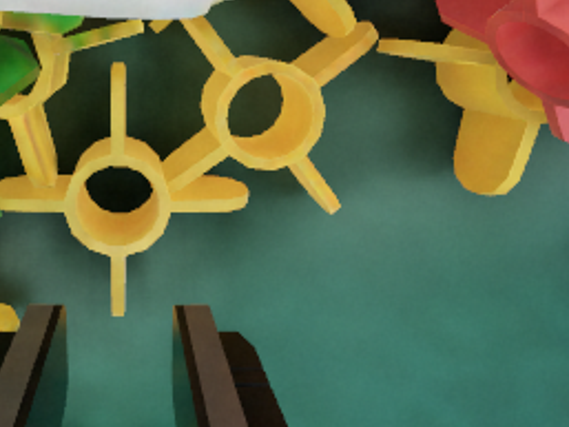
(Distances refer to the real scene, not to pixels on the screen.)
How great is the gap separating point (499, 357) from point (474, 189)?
0.054m

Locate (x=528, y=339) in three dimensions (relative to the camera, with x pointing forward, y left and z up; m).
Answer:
(0.162, -0.057, -0.030)

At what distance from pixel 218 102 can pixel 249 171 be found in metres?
0.030

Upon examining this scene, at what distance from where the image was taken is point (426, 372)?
15.7 centimetres

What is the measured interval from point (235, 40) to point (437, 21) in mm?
46

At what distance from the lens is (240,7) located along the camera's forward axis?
11.0 cm

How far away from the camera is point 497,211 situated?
0.480ft

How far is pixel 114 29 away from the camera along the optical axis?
0.282 feet

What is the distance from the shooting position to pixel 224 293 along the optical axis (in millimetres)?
133

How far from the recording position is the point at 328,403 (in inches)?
6.00

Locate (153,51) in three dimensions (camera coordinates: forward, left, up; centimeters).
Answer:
(10.8, 3.0, 3.7)

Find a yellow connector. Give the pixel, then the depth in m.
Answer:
(138,237), 0.102 m

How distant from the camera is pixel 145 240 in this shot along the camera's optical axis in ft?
0.333

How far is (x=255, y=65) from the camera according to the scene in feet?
0.315

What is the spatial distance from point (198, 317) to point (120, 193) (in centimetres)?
3.9
